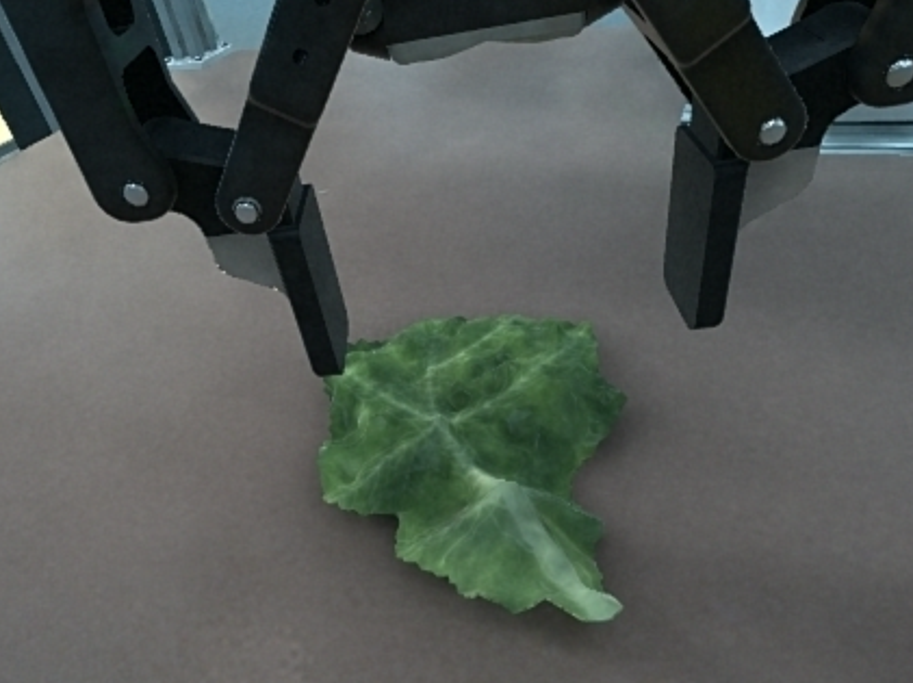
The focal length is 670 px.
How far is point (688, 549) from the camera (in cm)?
20.9
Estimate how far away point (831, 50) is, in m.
0.108
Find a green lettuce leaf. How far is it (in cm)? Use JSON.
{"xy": [458, 387], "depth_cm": 26.2}
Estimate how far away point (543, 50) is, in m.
0.622
